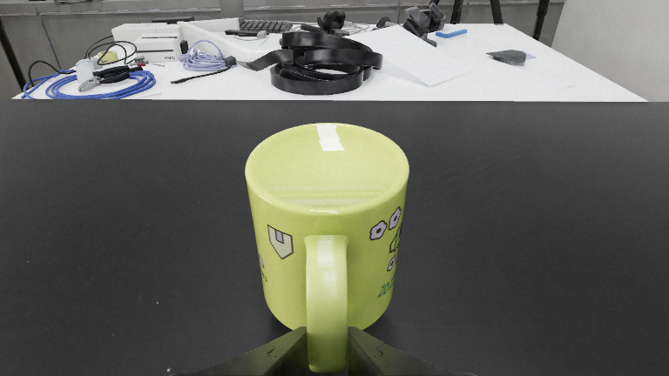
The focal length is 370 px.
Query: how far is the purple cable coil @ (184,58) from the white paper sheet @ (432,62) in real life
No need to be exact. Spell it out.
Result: Twenty-four inches.
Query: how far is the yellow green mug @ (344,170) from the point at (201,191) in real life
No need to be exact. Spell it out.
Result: Ten inches.
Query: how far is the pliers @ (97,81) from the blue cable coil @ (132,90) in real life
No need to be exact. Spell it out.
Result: Four inches.
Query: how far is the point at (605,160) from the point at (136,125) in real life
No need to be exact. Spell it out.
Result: Twenty-five inches.
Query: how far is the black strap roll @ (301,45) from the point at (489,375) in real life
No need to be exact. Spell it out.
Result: Twenty-seven inches.
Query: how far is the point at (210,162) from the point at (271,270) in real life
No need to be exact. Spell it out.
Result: Twelve inches.
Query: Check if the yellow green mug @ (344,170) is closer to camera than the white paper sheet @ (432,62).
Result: Yes.
